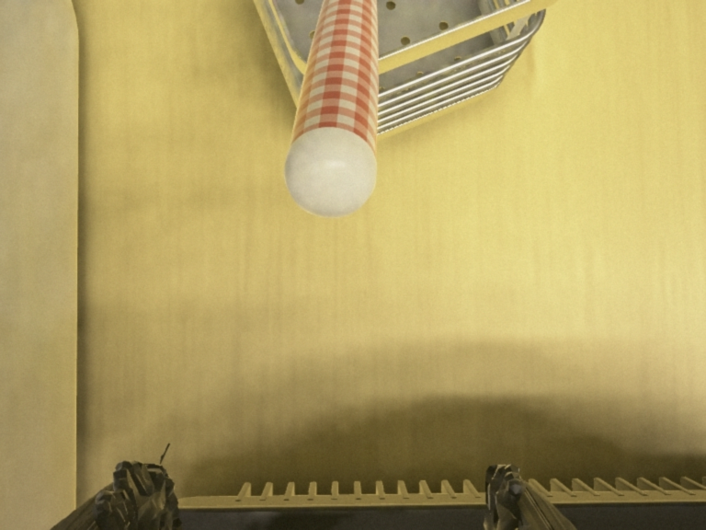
the spot at (543, 455) vs the utensil at pixel (343, 41), which is further away The spot at (543, 455)
Taking 30 centimetres as the threshold, is the spot at (356, 514) beyond it from the camera? Write 1 for yes and 0 for no. 0
In three-dimensional space, how far apart are the spot at (388, 487) and the utensil at pixel (343, 41)? 17.1 centimetres
